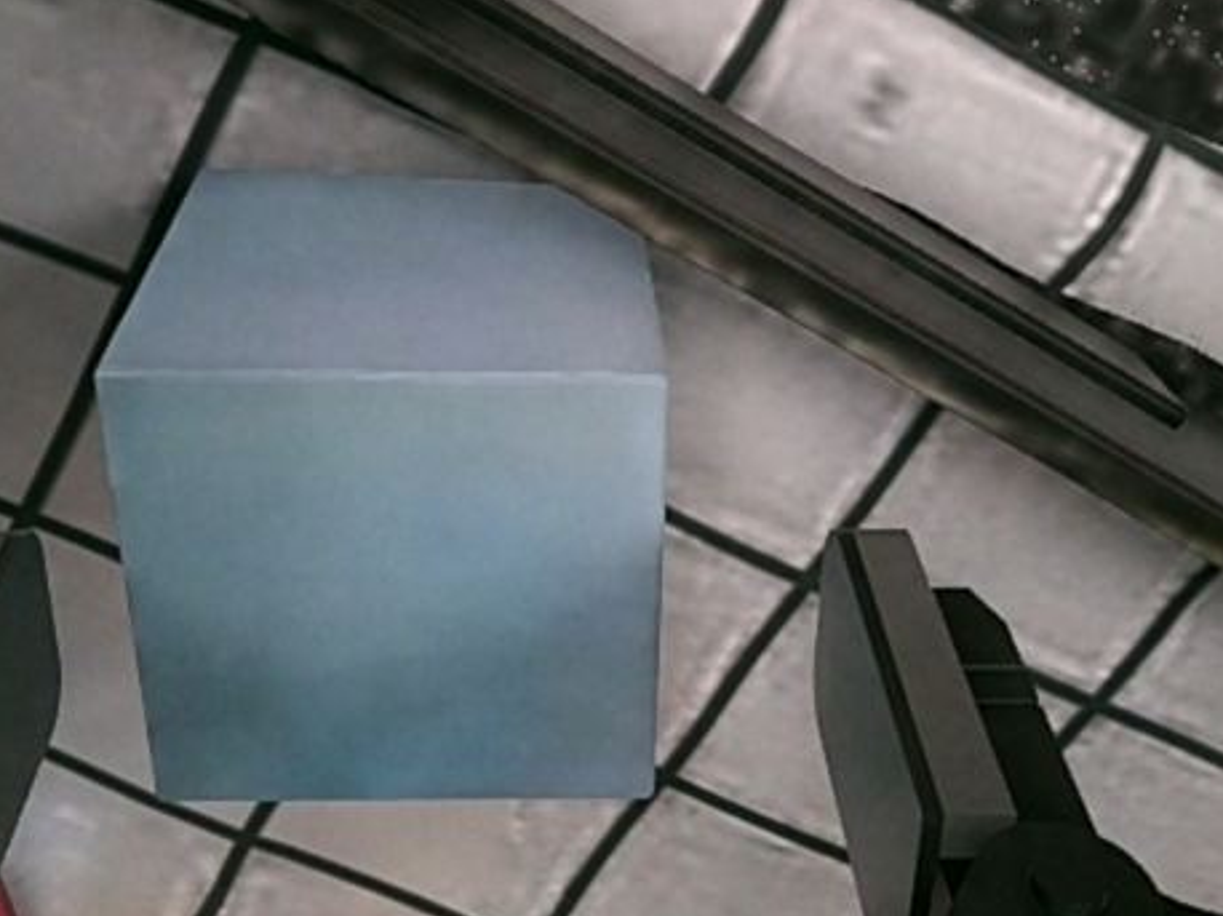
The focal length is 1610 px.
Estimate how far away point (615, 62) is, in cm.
16.4
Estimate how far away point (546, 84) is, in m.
0.153
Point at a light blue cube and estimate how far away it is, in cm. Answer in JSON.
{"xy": [345, 610], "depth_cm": 15.3}
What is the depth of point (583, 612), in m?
0.155
